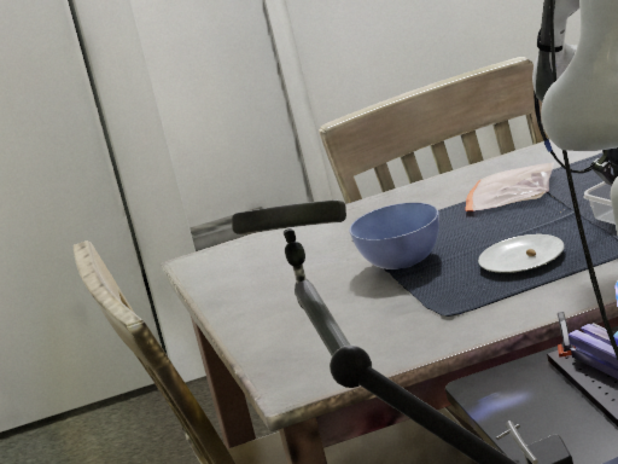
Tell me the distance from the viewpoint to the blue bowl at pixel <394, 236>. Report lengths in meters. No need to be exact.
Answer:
The camera is 4.1 metres from the blue bowl at pixel <394, 236>.
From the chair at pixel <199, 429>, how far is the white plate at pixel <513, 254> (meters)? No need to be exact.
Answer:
Roughly 0.6 metres in a straight line.
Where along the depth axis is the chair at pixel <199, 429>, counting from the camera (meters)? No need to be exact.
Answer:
Close to 3.8 metres.
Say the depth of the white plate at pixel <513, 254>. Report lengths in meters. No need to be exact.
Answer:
Estimated at 4.0 metres.
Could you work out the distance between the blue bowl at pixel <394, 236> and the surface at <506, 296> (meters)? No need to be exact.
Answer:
Just about 0.3 metres.
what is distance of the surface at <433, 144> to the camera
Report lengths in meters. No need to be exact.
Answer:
4.5 metres, roughly.
